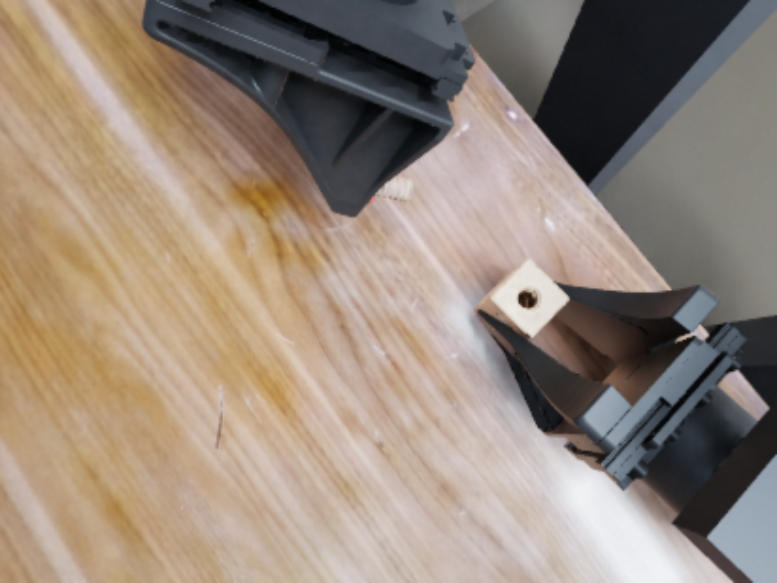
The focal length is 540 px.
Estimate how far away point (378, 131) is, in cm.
21.0
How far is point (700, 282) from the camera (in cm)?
121.6
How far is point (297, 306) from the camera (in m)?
0.34
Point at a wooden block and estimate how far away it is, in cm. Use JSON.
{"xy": [508, 300], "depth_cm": 27.5}
